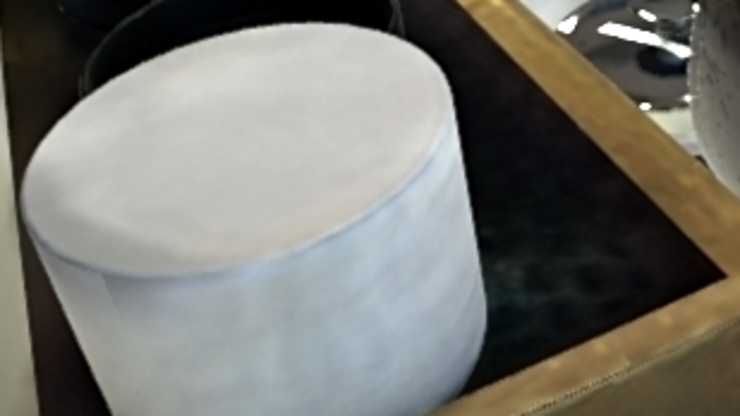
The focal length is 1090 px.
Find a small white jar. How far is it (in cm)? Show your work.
Position in the image: (247, 216)
Endpoints: (74, 331), (462, 160)
Size in pixels = sqrt((462 - 74)^2 + (331 - 160)^2) = 424 px
Real size: about 5.7 cm
Depth = focal length * real size / size in pixels = 1090 * 5.7 / 424 = 14.7 cm
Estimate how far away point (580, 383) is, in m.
0.156
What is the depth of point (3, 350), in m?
0.264
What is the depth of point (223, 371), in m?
0.141
